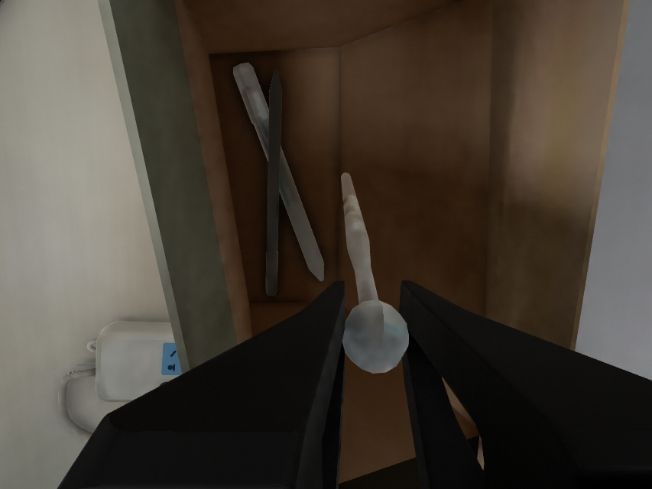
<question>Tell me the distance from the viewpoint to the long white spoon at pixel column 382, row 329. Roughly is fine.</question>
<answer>roughly 9 centimetres</answer>
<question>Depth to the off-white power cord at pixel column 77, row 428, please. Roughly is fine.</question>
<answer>roughly 40 centimetres</answer>
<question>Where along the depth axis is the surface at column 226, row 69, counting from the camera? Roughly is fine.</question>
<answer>roughly 34 centimetres</answer>
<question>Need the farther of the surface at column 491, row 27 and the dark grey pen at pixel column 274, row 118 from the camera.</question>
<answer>the dark grey pen at pixel column 274, row 118</answer>
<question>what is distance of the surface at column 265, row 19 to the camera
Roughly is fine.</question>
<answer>roughly 20 centimetres</answer>
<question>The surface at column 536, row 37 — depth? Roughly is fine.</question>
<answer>roughly 12 centimetres</answer>
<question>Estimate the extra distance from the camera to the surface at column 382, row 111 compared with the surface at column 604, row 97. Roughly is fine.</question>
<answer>roughly 16 centimetres</answer>
